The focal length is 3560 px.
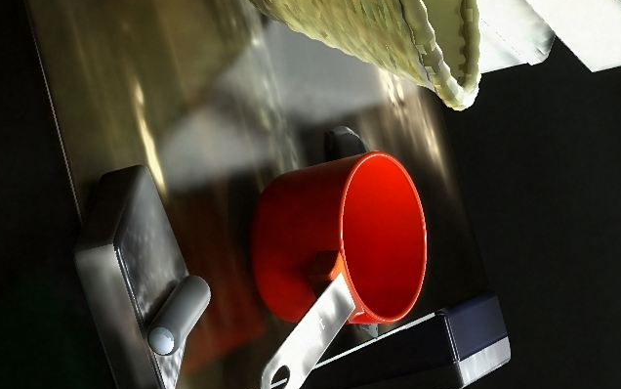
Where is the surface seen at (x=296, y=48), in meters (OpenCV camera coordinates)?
(-0.005, -0.054, 1.306)

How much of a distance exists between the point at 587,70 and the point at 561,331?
118 mm

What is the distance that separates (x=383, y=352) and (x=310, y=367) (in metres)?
0.316

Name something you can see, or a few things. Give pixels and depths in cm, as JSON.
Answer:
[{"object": "grey rectangular block", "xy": [121, 282], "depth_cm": 99.2}]

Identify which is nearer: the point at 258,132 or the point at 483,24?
the point at 258,132

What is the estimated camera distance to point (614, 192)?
1597 millimetres

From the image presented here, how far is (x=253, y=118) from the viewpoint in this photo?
1221mm

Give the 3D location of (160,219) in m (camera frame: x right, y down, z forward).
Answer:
(-0.043, 0.007, 1.030)

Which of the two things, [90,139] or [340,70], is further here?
[340,70]

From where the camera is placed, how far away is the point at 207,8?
1.198m

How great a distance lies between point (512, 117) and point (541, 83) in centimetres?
2.0

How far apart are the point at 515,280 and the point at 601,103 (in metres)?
0.089

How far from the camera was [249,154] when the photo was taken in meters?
1.204

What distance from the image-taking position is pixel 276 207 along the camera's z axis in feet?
3.814

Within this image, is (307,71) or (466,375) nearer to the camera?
(307,71)

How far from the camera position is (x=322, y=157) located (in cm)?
130.4

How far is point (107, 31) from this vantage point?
1078 mm

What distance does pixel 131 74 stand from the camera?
1.091 meters
